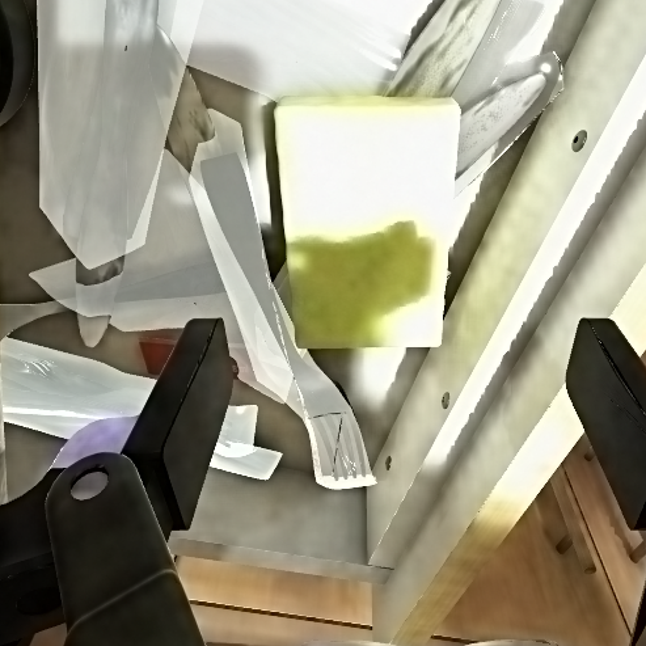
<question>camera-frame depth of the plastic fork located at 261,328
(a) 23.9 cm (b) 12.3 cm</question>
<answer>(a)</answer>
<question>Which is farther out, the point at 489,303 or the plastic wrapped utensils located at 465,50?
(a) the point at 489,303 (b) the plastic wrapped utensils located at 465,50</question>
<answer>(a)</answer>
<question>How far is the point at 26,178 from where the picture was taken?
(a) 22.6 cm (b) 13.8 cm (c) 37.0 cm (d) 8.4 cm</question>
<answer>(a)</answer>
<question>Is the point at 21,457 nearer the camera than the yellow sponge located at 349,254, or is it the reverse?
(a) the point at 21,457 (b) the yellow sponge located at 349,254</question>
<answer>(b)</answer>
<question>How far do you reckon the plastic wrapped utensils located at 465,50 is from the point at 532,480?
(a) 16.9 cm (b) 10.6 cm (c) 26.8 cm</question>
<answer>(a)</answer>
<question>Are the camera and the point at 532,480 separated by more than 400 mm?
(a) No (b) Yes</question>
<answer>(a)</answer>
